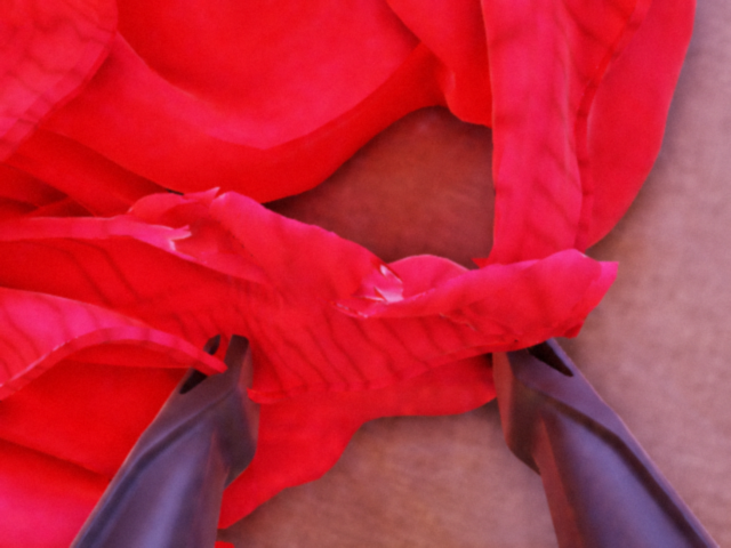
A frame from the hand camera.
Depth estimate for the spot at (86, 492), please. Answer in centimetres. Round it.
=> about 8 cm
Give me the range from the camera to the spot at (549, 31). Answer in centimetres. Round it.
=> about 6 cm
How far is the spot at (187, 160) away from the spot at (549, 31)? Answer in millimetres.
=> about 53 mm
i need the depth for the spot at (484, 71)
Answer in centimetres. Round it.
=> about 9 cm
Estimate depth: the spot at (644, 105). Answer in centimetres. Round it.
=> about 9 cm
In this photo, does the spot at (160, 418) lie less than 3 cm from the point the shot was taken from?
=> nope
